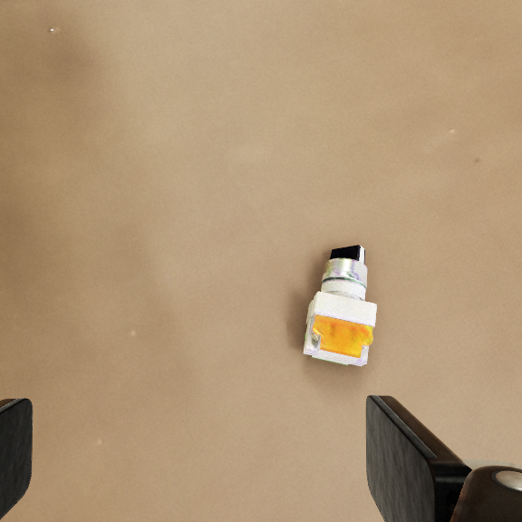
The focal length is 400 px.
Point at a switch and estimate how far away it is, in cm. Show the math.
Pixel: (342, 296)
Opposite edges: (335, 362), (351, 245)
Size in pixels = √((351 − 335)² + (362 − 245)²) = 118 px
Physical size ≈ 7.6 cm
Depth = focal length × physical size ÷ size in pixels = 400 × 7.6 ÷ 118 = 25.8 cm
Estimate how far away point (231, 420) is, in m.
0.246
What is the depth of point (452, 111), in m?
0.333
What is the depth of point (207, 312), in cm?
26.8
